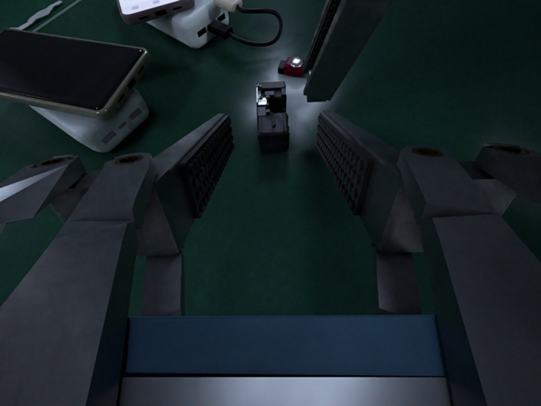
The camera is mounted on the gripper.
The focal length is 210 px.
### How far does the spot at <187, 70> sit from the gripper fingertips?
about 0.185 meters

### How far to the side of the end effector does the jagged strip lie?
left 0.317 meters

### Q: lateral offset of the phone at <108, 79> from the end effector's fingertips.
left 0.141 meters

